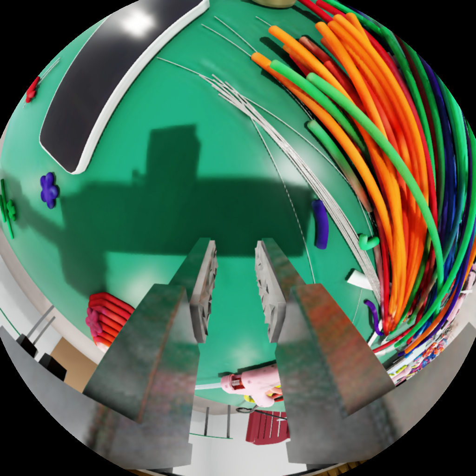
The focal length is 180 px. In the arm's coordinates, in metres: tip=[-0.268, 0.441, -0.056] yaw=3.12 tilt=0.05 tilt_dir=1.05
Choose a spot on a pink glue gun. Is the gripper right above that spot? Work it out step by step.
Pink glue gun: pixel (258, 388)
Spot straight below the gripper: (237, 228)
Gap right in the picture: about 0.026 m
Gap up in the picture: about -0.189 m
Picture right, in the arm's axes = (cos(yaw), sin(yaw)) = (cos(3.12), sin(3.12)) = (-1.000, 0.022)
Picture up, in the arm's axes = (-sin(yaw), cos(yaw)) = (-0.022, -1.000)
Move = gap right * picture right + gap up * picture up = 0.026 * (-1.000, 0.022) + (-0.189) * (-0.022, -1.000) = (-0.022, 0.190) m
Goal = tip + move = (-0.268, 0.441) + (-0.022, 0.190) = (-0.290, 0.631) m
Distance to move = sqrt((-0.022)^2 + 0.190^2) = 0.191 m
Lined up (within 0.02 m)? 0.191 >= 0.02, so no
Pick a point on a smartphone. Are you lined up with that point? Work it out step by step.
Smartphone: pixel (89, 115)
Spot straight below the gripper: (237, 228)
Gap right in the picture: about -0.091 m
Gap up in the picture: about 0.080 m
Picture right, in the arm's axes = (cos(yaw), sin(yaw)) = (cos(3.12), sin(3.12)) = (-1.000, 0.022)
Picture up, in the arm's axes = (-sin(yaw), cos(yaw)) = (-0.022, -1.000)
Move = gap right * picture right + gap up * picture up = -0.091 * (-1.000, 0.022) + 0.080 * (-0.022, -1.000) = (0.089, -0.082) m
Goal = tip + move = (-0.268, 0.441) + (0.089, -0.082) = (-0.179, 0.359) m
Distance to move = sqrt(0.089^2 + (-0.082)^2) = 0.121 m
Lined up (within 0.02 m)? 0.121 >= 0.02, so no
